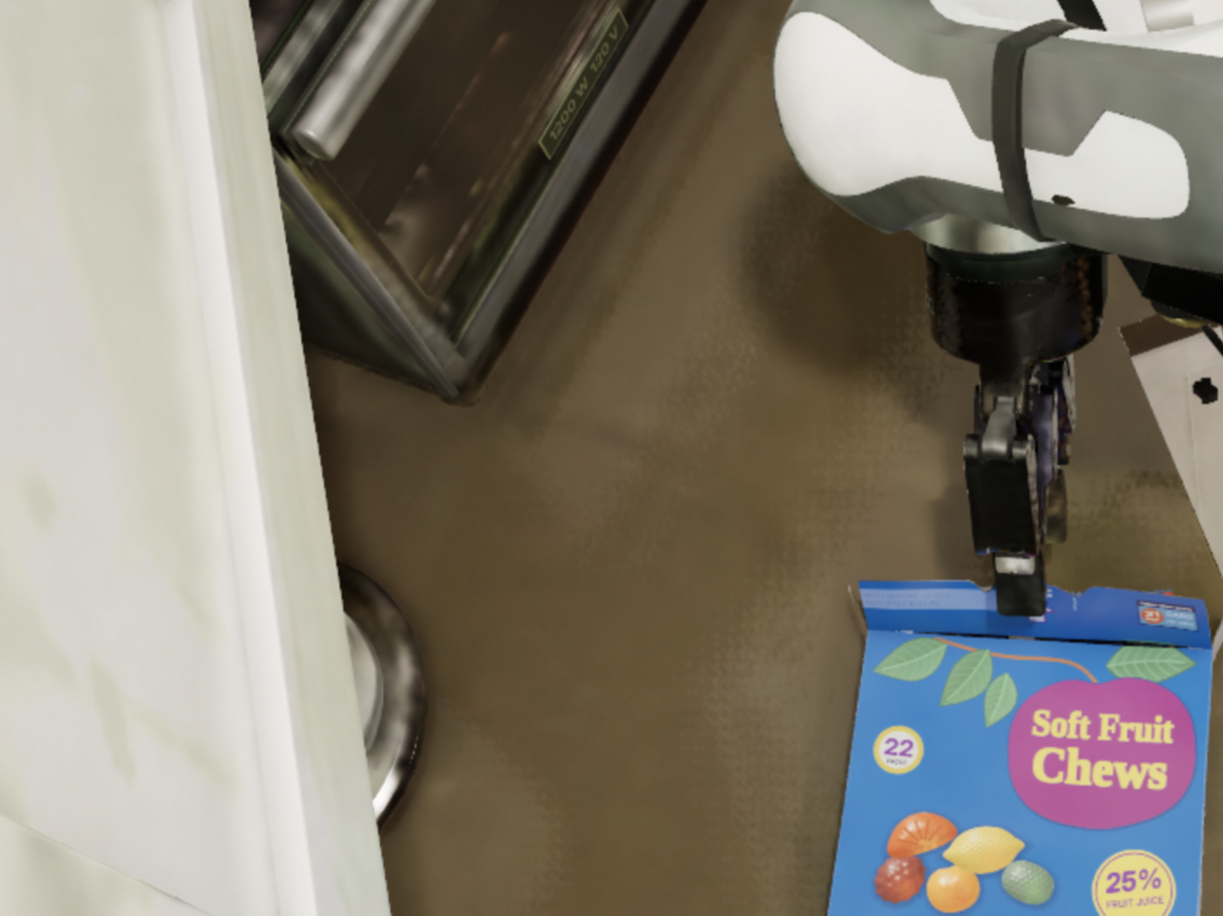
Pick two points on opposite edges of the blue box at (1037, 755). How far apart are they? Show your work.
Physical size ~ 16.7 cm
Endpoints: (852, 743), (1207, 766)
Size in pixels = sqrt((1207 - 852)**2 + (766 - 743)**2) = 356 px
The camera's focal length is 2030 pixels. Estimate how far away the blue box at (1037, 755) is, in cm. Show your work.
Depth = focal length * physical size / size in pixels = 2030 * 16.7 / 356 = 95.2 cm
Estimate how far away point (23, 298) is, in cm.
50.2
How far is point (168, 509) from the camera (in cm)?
54.8
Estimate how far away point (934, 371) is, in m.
1.128
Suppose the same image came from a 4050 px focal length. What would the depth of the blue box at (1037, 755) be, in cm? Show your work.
Depth = focal length * physical size / size in pixels = 4050 * 16.7 / 356 = 190.0 cm
